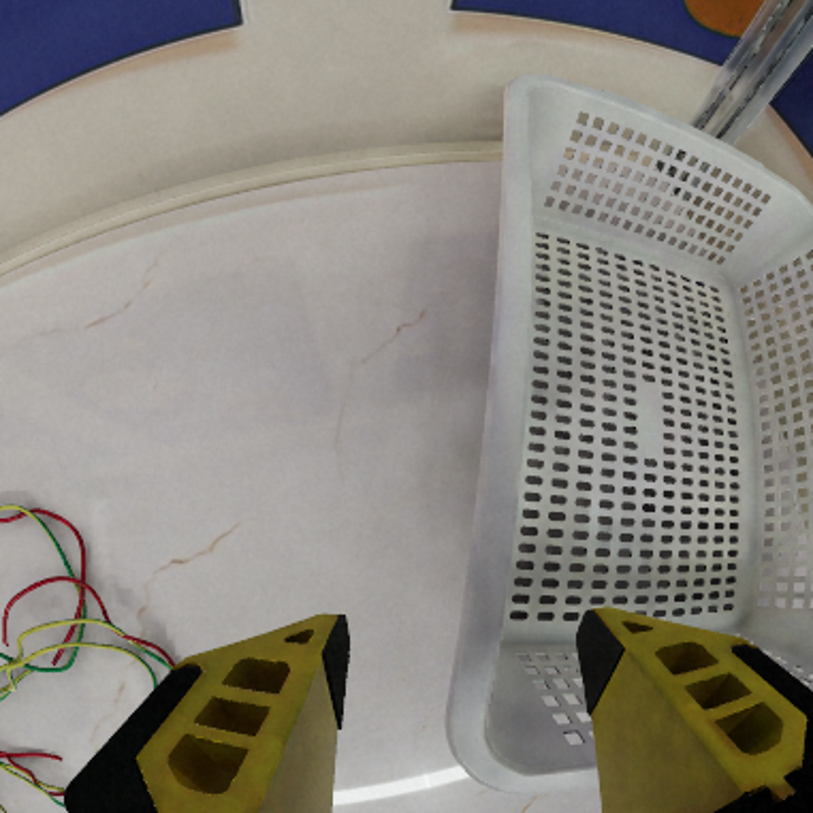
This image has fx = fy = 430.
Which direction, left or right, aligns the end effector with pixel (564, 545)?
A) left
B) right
B
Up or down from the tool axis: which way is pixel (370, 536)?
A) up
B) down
B
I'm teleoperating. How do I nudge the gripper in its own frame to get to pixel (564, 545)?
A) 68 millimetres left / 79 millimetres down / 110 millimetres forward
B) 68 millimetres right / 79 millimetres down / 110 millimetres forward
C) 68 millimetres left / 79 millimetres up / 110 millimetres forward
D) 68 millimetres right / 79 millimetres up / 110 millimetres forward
B
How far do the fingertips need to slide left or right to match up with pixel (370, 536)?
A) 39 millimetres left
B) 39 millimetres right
A
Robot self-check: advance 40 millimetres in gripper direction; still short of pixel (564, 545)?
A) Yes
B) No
A
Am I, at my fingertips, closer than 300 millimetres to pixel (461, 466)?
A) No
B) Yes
B
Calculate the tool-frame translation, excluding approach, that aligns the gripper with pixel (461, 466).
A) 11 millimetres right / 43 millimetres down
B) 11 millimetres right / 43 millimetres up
A
